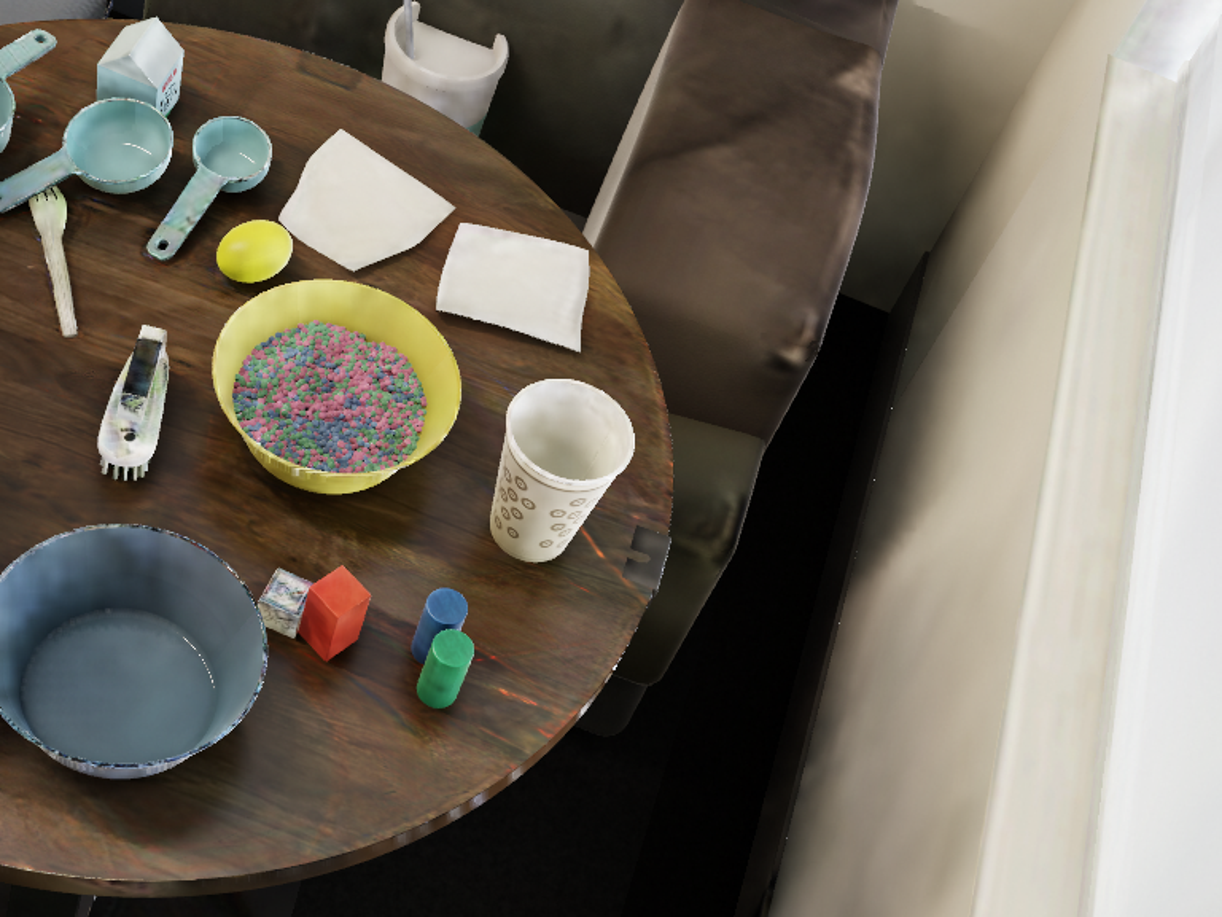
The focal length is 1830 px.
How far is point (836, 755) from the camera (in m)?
2.187
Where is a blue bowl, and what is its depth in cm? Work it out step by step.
Position in the image: (137, 663)
Endpoints: (133, 524), (133, 778)
Span in pixels = 778 - 524 = 254 px
Actual span ≈ 16.6 cm
Depth = focal length × actual span / span in pixels = 1830 × 16.6 / 254 = 119.6 cm
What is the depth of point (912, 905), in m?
1.626
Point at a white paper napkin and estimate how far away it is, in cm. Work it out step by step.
Position in the image: (350, 223)
Endpoints: (302, 172), (412, 246)
Span in pixels = √((412 - 302)² + (246 - 172)²) = 133 px
Actual span ≈ 11.2 cm
Depth = focal length × actual span / span in pixels = 1830 × 11.2 / 133 = 154.1 cm
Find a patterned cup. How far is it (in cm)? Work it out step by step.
Position in the image: (564, 467)
Endpoints: (493, 534), (601, 390)
Span in pixels = √((601 - 493)² + (534 - 390)²) = 180 px
Actual span ≈ 13.5 cm
Depth = focal length × actual span / span in pixels = 1830 × 13.5 / 180 = 137.2 cm
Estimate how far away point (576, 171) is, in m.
2.526
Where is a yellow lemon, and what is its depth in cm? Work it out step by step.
Position in the image: (236, 252)
Endpoints: (218, 250), (292, 250)
Span in pixels = 292 - 218 = 74 px
Actual span ≈ 5.6 cm
Depth = focal length × actual span / span in pixels = 1830 × 5.6 / 74 = 138.5 cm
